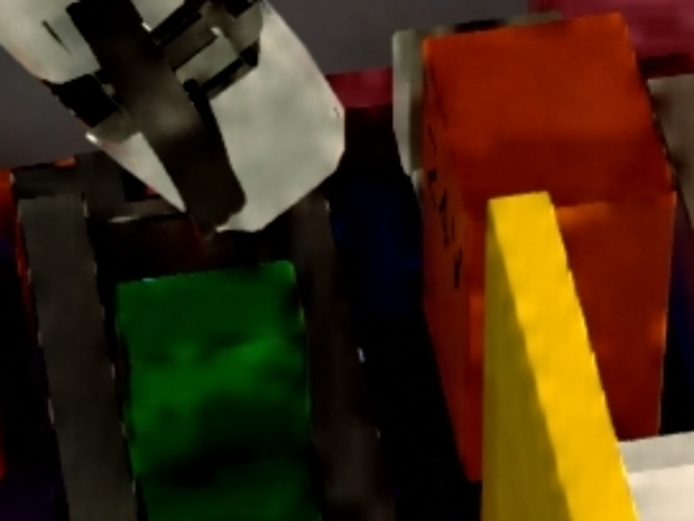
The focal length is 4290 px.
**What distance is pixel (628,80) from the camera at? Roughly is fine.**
0.45 m

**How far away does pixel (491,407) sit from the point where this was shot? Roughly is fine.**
0.28 m

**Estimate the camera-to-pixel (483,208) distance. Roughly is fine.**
0.44 m

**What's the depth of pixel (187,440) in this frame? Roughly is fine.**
0.47 m

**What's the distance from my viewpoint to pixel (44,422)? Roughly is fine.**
0.51 m

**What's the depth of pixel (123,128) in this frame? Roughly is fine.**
0.32 m

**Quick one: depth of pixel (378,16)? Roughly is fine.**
0.58 m

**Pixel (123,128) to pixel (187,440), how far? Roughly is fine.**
0.15 m

